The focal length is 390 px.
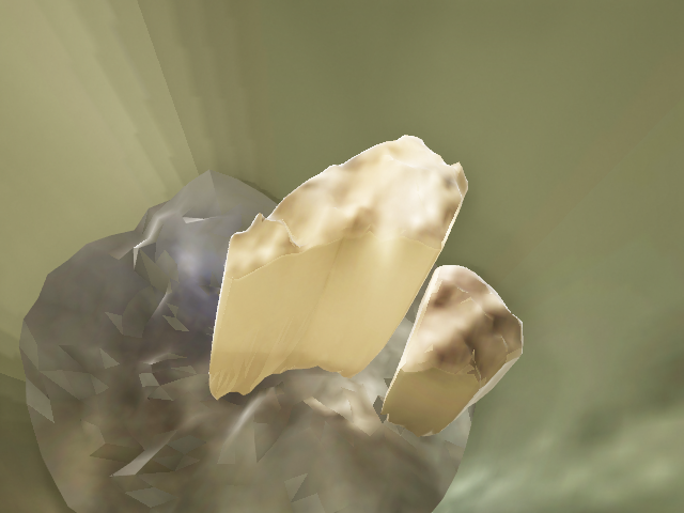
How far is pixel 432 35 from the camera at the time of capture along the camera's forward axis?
0.518ft

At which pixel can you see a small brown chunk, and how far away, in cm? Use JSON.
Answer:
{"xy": [479, 352], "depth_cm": 12.9}

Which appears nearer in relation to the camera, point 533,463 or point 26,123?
point 533,463

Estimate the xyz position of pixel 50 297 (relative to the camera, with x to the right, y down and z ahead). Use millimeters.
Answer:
(-145, 20, 196)

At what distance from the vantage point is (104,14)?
167 mm

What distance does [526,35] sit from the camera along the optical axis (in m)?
0.137

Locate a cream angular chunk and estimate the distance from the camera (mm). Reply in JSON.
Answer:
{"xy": [372, 227], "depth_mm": 132}

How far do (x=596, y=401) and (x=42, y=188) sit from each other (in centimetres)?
25.0

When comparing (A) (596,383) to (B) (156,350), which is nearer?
(A) (596,383)

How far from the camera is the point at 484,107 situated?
0.160 metres

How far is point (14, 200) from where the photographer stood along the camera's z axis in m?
0.186

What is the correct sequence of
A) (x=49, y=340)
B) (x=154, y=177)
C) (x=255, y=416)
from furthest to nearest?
(x=154, y=177) → (x=49, y=340) → (x=255, y=416)

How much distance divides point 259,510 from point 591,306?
138 millimetres

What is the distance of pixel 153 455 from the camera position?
16.1 centimetres

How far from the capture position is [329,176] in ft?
0.470

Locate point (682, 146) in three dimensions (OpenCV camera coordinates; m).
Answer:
(0.093, -0.030, 0.108)

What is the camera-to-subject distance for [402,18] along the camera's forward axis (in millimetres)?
160

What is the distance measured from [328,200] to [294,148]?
9.8 cm

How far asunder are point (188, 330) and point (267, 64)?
0.449 ft
